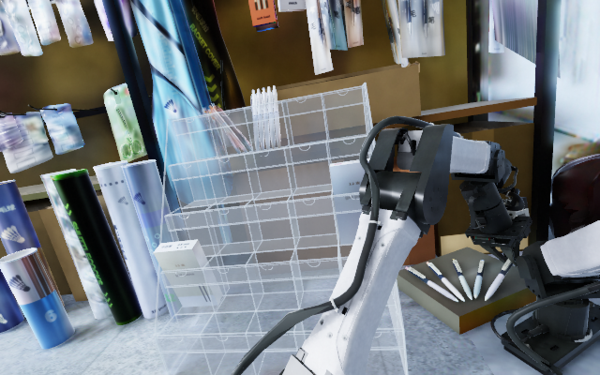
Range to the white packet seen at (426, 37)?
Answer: 726 mm.
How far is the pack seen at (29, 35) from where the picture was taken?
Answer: 784 mm.
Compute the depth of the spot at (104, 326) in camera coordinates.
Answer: 706 mm.
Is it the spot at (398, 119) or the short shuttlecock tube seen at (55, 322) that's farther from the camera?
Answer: The short shuttlecock tube seen at (55, 322).
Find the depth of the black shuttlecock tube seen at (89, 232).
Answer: 630 mm.
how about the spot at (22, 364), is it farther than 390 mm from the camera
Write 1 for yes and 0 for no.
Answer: 1
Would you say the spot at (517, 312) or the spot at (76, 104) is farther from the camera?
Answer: The spot at (76, 104).
